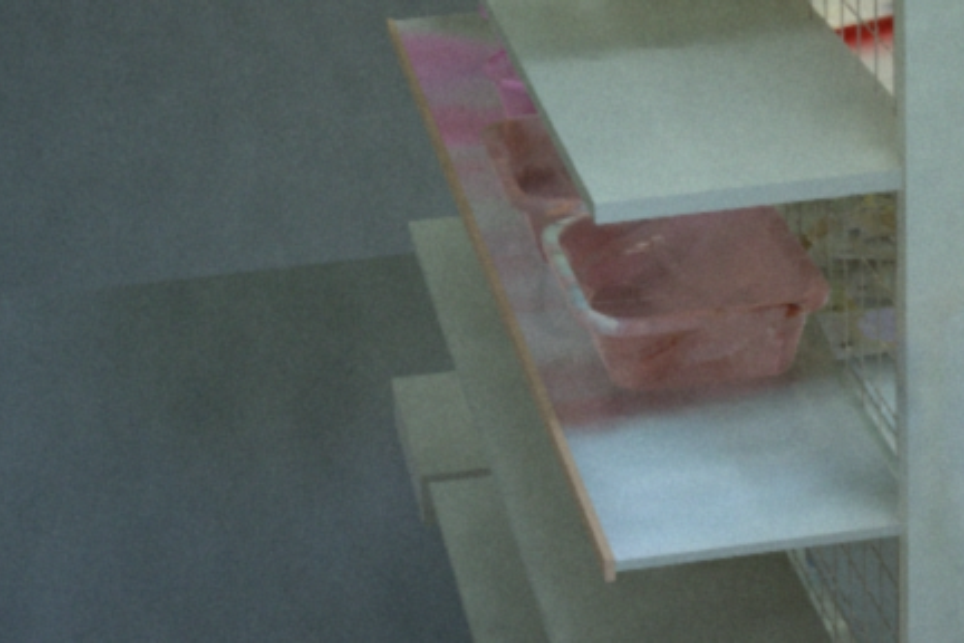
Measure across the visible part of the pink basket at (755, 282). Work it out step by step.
Physical size ≈ 27.7 cm
Edge pixels: (569, 305), (829, 291)
Size in pixels = √((829 - 569)² + (305 - 291)²) = 260 px
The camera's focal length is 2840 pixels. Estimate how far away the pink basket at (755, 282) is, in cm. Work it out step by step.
Distance = focal length × physical size / size in pixels = 2840 × 27.7 / 260 = 302.6 cm
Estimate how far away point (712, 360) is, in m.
3.025
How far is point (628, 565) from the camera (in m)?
2.703
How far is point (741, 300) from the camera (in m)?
3.220
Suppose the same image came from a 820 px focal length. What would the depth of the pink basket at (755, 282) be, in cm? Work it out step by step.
Distance = focal length × physical size / size in pixels = 820 × 27.7 / 260 = 87.4 cm
